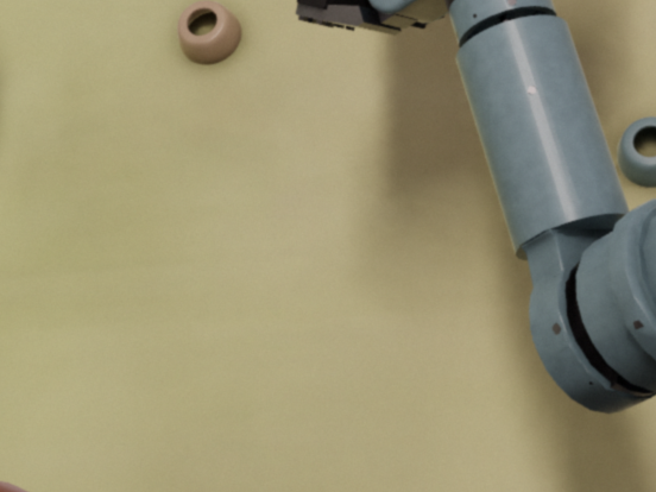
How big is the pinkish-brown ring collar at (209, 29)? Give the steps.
True size ≈ 3.8 cm
Opposite edges: (184, 55), (230, 9)
Apparent size = sqrt((230 - 184)^2 + (55 - 9)^2) = 65 px
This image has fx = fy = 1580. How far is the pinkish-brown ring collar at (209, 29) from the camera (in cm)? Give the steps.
Depth = focal length * true size / apparent size = 1580 * 3.8 / 65 = 92.4 cm
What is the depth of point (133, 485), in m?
0.83
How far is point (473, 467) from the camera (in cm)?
79.7
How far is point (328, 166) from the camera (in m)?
0.88
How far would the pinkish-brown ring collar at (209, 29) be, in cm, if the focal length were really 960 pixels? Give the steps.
Depth = focal length * true size / apparent size = 960 * 3.8 / 65 = 56.1 cm
